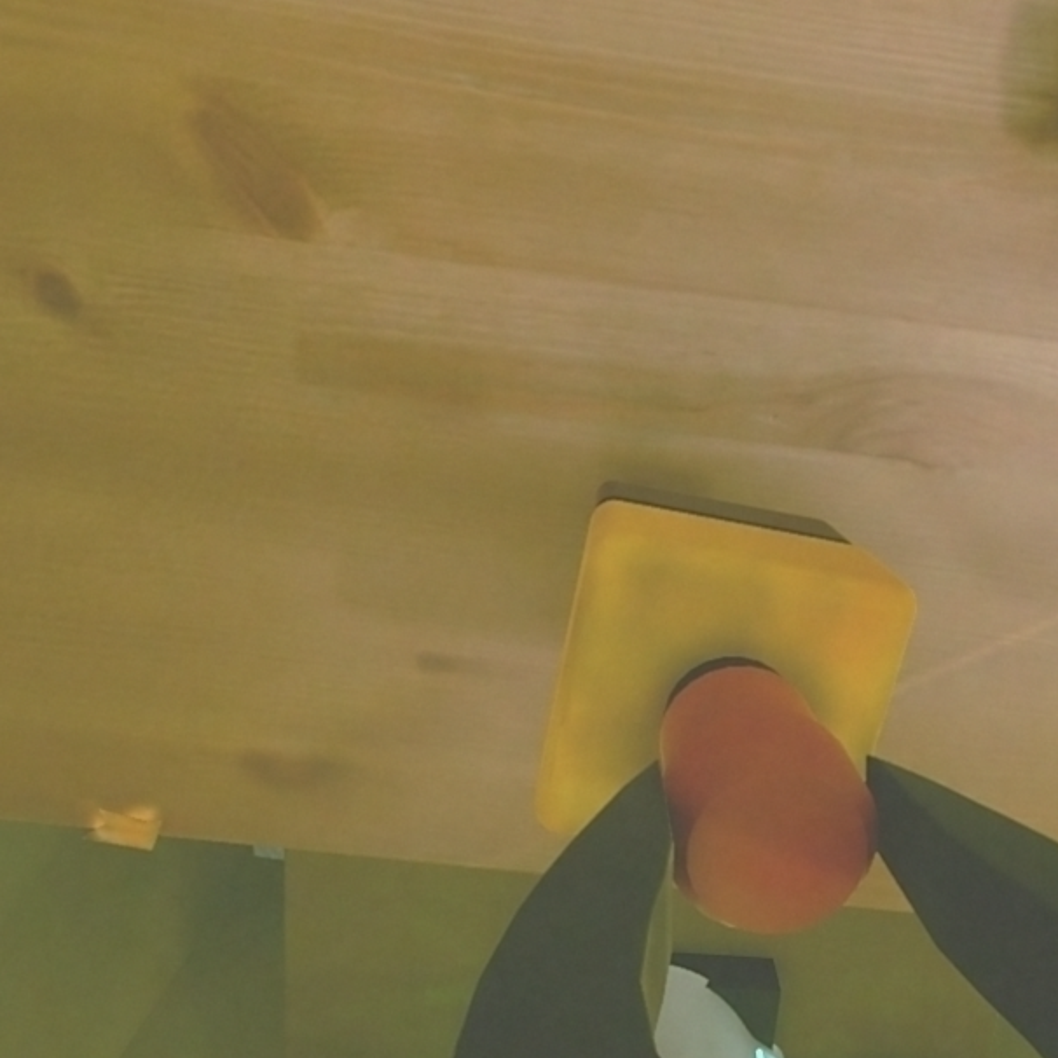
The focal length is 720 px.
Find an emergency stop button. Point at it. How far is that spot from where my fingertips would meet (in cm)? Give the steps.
Where the fingertips would meet: pixel (752, 790), depth: about 13.9 cm
Emergency stop button: pixel (687, 606), depth: about 15.4 cm
Forward = object depth - fingertip depth = 15.4 - 13.9 = 1.5 cm
Right of the fingertips: about -1.1 cm
Down from the fingertips: about -3.3 cm
Total distance = sqrt(forward^2 + right^2 + down^2) = sqrt(1.5^2 + (-1.1)^2 + (-3.3)^2) = 3.8 cm
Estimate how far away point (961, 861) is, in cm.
10.2
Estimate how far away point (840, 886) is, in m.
0.119
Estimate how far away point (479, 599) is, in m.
0.265
